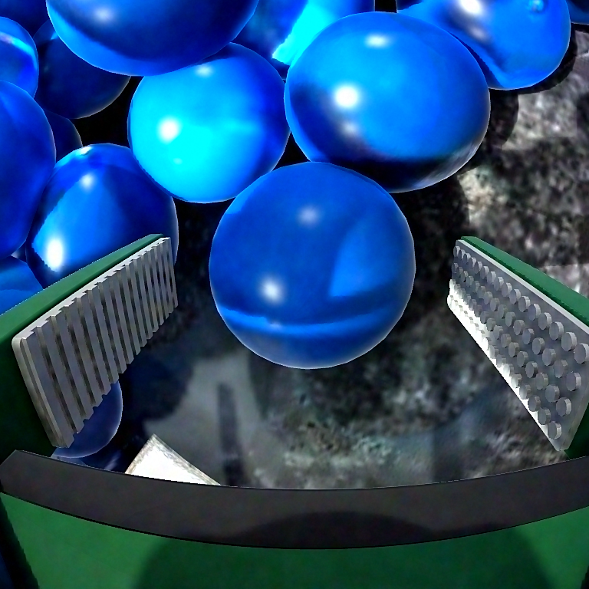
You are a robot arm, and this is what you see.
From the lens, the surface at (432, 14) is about 99 millimeters away.
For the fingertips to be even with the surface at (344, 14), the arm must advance 12 millimeters.
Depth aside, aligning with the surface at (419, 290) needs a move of 42 millimeters right and 18 millimeters down.
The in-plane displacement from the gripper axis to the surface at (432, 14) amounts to 41 millimeters right and 85 millimeters up.
